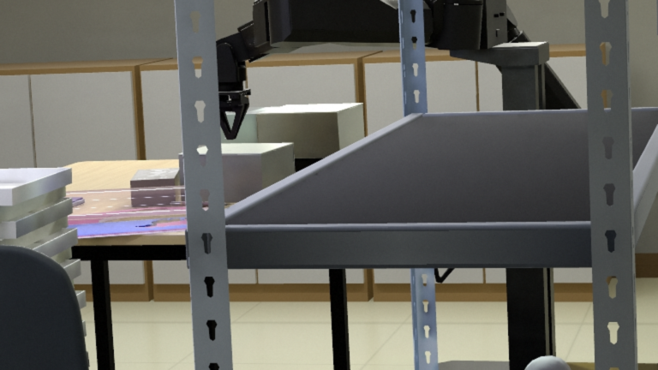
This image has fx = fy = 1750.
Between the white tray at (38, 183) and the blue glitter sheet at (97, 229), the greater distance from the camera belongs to the blue glitter sheet.
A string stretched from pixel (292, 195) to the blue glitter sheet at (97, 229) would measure 1.53 metres.
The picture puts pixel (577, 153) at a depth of 2.15 metres.
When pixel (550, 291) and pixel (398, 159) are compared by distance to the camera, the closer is pixel (398, 159).
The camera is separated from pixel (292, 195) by 1.89 metres.
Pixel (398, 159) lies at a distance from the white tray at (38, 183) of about 0.93 metres.
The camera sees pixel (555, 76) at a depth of 3.93 metres.
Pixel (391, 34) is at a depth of 3.42 metres.
